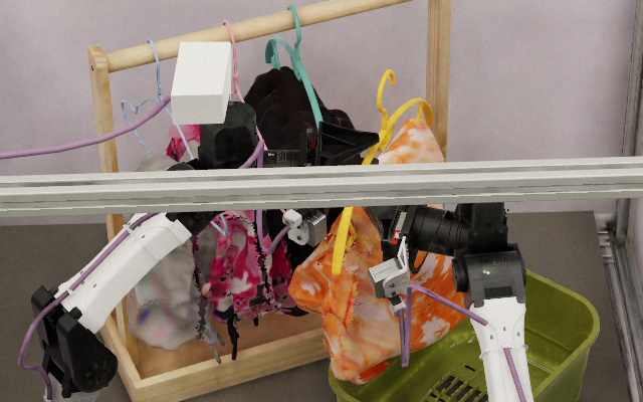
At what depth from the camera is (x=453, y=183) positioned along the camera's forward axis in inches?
72.45

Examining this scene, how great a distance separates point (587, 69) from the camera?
3081 millimetres

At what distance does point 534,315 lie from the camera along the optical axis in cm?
290.8

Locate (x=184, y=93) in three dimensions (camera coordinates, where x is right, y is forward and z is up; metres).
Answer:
(-0.133, 1.852, 0.104)

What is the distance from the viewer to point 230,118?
2.419 meters

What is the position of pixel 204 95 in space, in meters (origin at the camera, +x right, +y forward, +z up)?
(-0.114, 1.852, 0.102)

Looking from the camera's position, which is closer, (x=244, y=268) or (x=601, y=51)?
(x=244, y=268)

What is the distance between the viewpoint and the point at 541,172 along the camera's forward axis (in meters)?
1.845

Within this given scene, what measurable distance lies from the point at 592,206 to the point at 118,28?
868mm

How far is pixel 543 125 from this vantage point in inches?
123.99

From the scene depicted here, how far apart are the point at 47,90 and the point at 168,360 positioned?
1.589 ft

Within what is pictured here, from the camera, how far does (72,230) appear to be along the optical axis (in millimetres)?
3251

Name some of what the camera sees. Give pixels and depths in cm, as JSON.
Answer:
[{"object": "teal hanger", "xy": [269, 48], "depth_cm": 294.1}, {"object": "pink hanger", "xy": [236, 84], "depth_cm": 272.6}, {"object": "yellow hanger", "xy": [380, 147], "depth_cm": 253.3}, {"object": "blue hanger", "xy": [158, 70], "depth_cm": 266.3}]

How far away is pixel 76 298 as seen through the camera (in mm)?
2400

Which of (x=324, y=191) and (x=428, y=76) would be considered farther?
(x=428, y=76)

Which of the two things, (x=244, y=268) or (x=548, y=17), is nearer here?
(x=244, y=268)

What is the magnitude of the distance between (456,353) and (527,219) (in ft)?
1.191

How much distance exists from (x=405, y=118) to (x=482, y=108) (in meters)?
0.128
